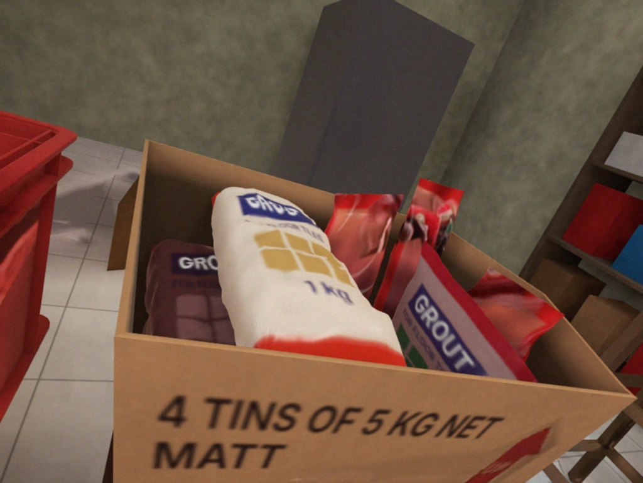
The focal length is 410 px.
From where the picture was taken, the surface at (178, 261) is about 435mm away.
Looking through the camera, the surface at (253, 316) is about 269mm away.
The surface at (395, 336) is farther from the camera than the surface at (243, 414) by 69mm.
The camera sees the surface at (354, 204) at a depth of 495mm.
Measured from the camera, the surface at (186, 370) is 205mm away.
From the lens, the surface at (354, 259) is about 499mm away.
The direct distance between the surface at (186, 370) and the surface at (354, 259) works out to 316mm.
